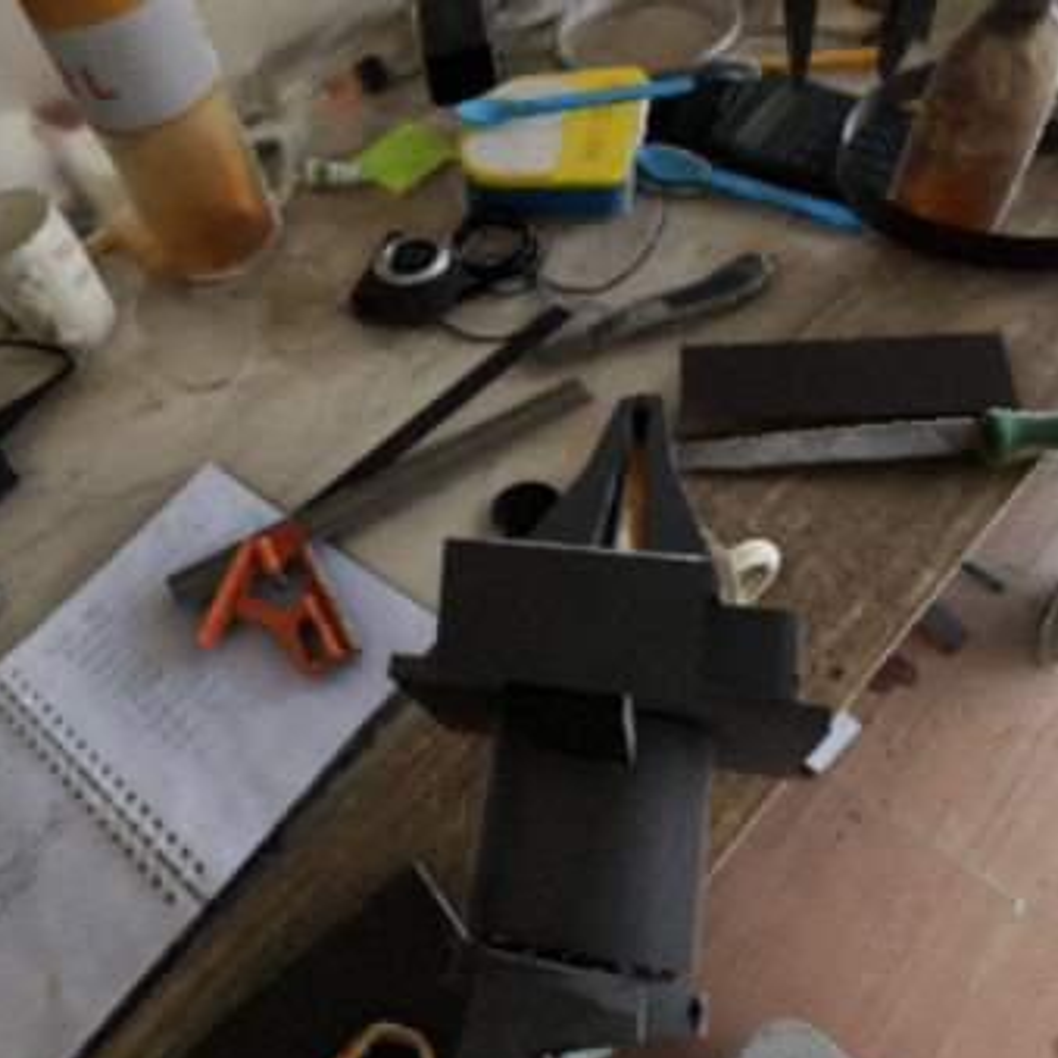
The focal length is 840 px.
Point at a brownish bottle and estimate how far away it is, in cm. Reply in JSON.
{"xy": [1022, 70], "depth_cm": 45.0}
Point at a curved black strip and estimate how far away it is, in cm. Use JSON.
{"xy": [919, 232], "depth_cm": 53.6}
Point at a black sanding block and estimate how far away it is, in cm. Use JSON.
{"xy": [766, 388], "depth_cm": 49.6}
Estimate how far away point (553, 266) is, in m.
0.63
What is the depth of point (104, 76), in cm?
54.6
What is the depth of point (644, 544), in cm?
20.7
